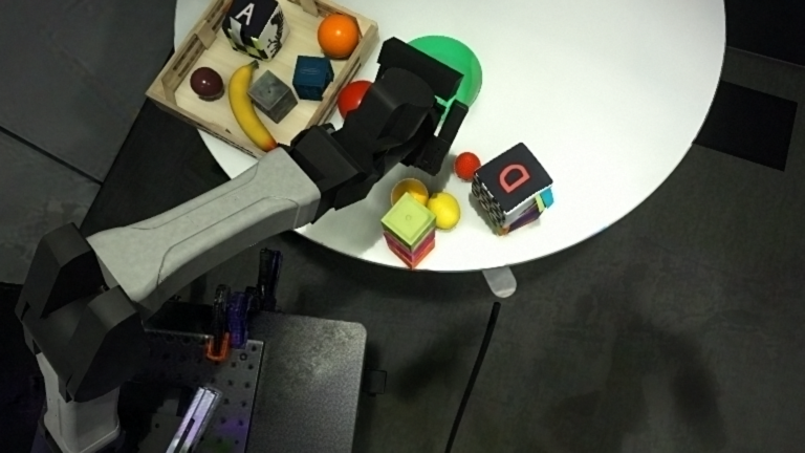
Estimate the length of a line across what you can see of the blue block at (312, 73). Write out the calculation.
Physical span ~ 7.5 cm
Edges: (310, 100), (315, 56)
Apparent span = sqrt((315 - 310)**2 + (100 - 56)**2) = 44 px
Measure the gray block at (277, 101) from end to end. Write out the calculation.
Physical span ~ 7.5 cm
Edges: (256, 80), (289, 113)
Apparent span = sqrt((289 - 256)**2 + (113 - 80)**2) = 47 px
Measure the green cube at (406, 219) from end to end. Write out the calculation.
Physical span ~ 6.4 cm
Edges: (392, 207), (426, 236)
Apparent span = sqrt((426 - 392)**2 + (236 - 207)**2) = 45 px
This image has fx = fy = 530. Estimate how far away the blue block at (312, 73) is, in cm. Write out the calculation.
Depth = focal length * physical span / apparent span = 530 * 7.5 / 44 = 90.3 cm
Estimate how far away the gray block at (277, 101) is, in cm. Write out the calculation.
Depth = focal length * physical span / apparent span = 530 * 7.5 / 47 = 84.6 cm
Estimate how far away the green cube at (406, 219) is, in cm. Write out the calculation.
Depth = focal length * physical span / apparent span = 530 * 6.4 / 45 = 75.4 cm
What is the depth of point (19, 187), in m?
1.401
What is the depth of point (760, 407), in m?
1.452
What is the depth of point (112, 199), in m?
1.697
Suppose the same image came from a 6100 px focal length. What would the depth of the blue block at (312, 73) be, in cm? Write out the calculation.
Depth = focal length * physical span / apparent span = 6100 * 7.5 / 44 = 1039.8 cm
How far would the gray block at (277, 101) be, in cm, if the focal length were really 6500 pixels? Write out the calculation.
Depth = focal length * physical span / apparent span = 6500 * 7.5 / 47 = 1037.2 cm
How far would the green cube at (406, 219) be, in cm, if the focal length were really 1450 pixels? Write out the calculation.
Depth = focal length * physical span / apparent span = 1450 * 6.4 / 45 = 206.2 cm
